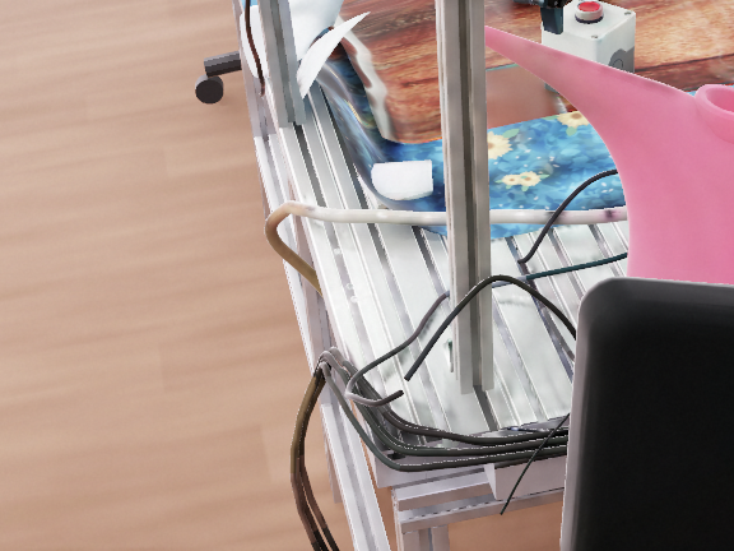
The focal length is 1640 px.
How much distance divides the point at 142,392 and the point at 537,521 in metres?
0.676

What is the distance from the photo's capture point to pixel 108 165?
3099 millimetres

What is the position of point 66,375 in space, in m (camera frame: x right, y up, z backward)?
(-0.479, -0.160, -2.615)

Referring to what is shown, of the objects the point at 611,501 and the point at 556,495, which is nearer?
the point at 611,501

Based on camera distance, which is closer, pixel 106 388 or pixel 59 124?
pixel 106 388

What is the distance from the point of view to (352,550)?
226.1 centimetres

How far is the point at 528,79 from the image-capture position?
1766mm

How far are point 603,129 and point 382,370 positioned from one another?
11.64 inches

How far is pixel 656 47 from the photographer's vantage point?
1796 millimetres

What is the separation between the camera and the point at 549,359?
1.399m

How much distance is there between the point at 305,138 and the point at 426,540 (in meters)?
0.508

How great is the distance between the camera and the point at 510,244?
155.5 centimetres

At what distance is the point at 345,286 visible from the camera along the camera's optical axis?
60.03 inches

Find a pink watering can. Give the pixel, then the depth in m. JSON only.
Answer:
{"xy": [681, 153], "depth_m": 1.255}

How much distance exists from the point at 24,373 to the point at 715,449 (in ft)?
6.182

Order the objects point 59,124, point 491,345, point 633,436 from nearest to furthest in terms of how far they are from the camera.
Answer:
1. point 633,436
2. point 491,345
3. point 59,124

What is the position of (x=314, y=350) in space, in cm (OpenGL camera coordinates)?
(-7.0, -9.8, -216.3)

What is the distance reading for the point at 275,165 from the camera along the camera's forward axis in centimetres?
272.0
